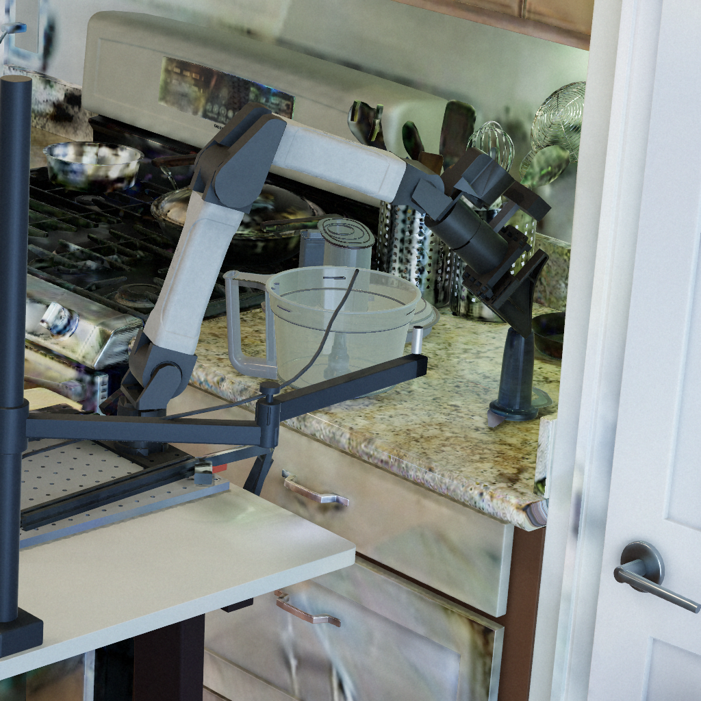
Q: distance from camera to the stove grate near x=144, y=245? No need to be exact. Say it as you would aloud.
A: Three hundred eighty-nine centimetres
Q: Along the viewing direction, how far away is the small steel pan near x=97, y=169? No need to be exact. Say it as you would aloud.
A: Four hundred eleven centimetres
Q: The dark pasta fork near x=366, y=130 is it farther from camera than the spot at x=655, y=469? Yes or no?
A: Yes
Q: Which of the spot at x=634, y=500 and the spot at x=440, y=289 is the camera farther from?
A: The spot at x=440, y=289
